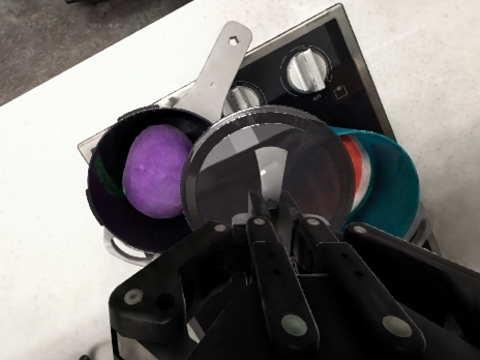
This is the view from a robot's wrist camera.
How far must you still advance to be level with the hob knob near (x=315, y=70), in inches? -> 4.4 inches
In this wrist-cam shot, is the hob knob near (x=315, y=70) on the left or the right side of the fingers? -> right
From the gripper's perspective, how far above or below its aim is the hob knob near (x=315, y=70), in inches? -> up: 3.3 inches
